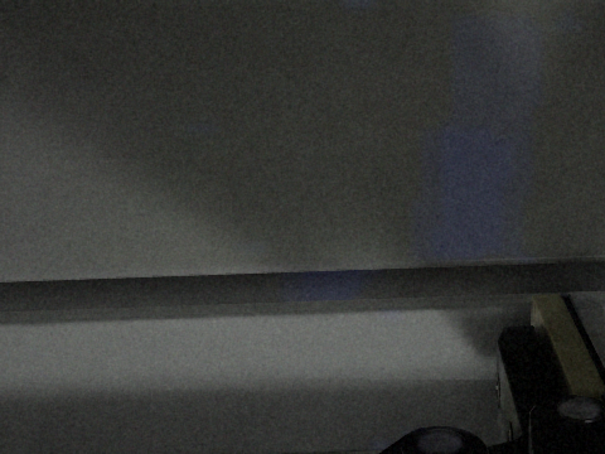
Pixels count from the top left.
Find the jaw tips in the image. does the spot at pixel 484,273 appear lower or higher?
Higher
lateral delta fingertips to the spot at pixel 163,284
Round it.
Left: 7 cm
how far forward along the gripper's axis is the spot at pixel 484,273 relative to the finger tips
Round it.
~1 cm
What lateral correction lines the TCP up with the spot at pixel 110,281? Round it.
Left: 8 cm
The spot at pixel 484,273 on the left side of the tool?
Yep
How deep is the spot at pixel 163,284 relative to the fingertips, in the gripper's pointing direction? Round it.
~1 cm
